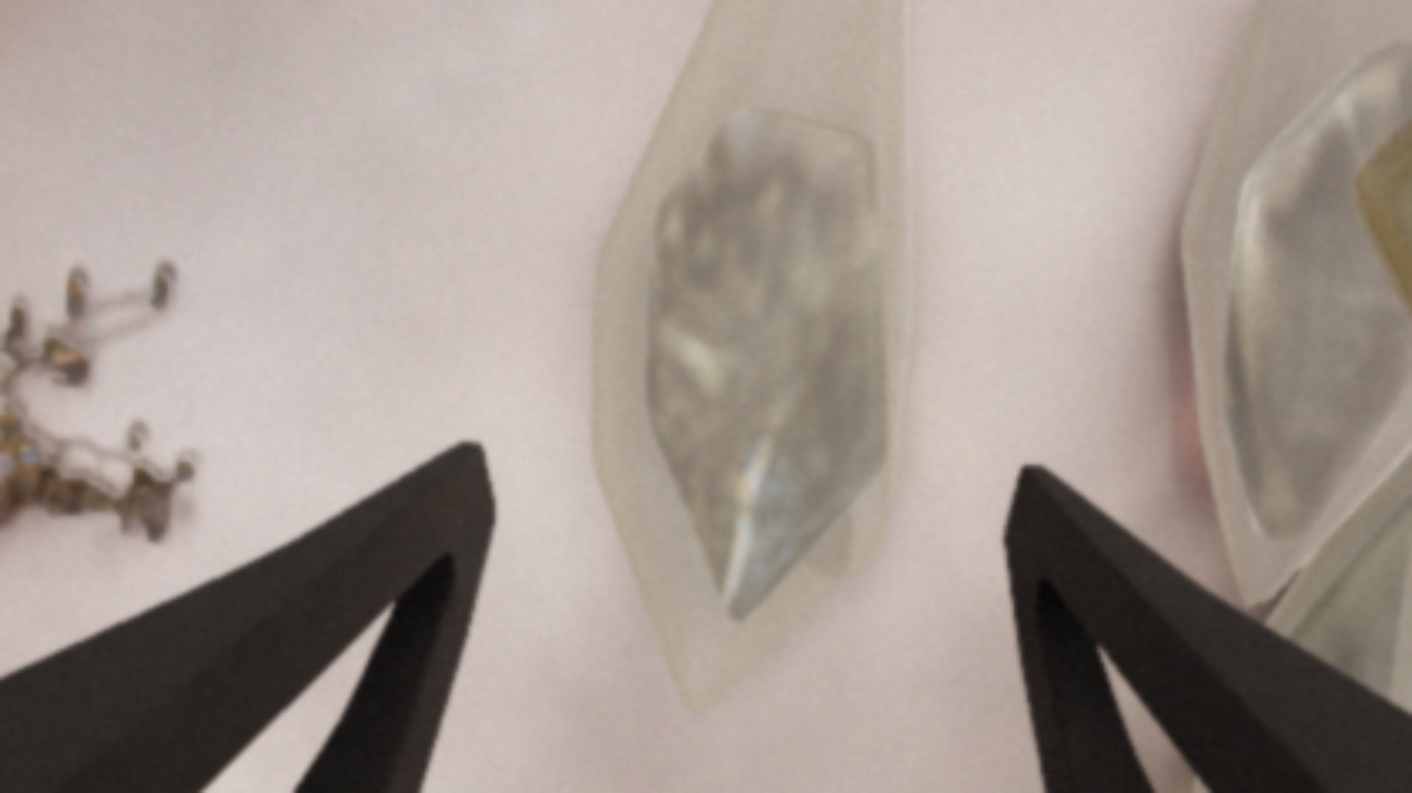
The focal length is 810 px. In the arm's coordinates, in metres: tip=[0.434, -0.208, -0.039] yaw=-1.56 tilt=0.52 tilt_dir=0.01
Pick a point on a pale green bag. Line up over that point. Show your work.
Pale green bag: pixel (764, 379)
Spot straight below the gripper: (757, 439)
Gap right in the image ~ 0.001 m
Gap up in the image ~ 0.011 m
Image right, in the arm's axes = (cos(yaw), sin(yaw)) = (cos(-1.56), sin(-1.56)) = (0.011, -1.000)
Image up, in the arm's axes = (-sin(yaw), cos(yaw)) = (1.000, 0.011)
Move = gap right * image right + gap up * image up = 0.001 * (0.011, -1.000) + 0.011 * (1.000, 0.011) = (0.011, -0.001) m
New position = tip + move = (0.434, -0.208) + (0.011, -0.001) = (0.445, -0.209) m
Length of the move = sqrt(0.011**2 + (-0.001)**2) = 0.011 m
Lined up already (within 0.02 m)? 0.011 < 0.02, so yes
